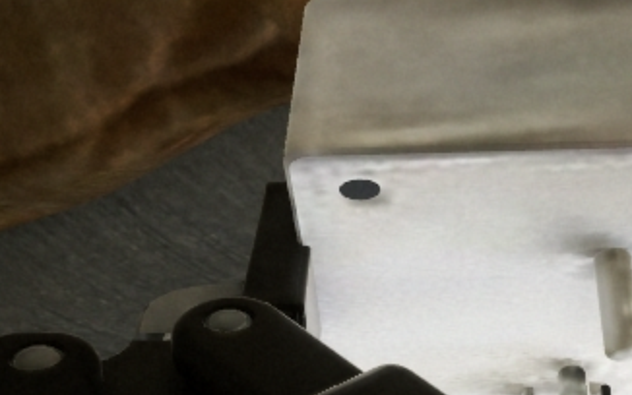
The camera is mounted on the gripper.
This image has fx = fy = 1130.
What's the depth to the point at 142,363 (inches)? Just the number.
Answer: 4.8
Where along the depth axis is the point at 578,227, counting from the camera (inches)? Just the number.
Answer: 5.3
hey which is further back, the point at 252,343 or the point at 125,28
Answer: point at 125,28
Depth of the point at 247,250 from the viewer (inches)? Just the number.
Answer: 17.4
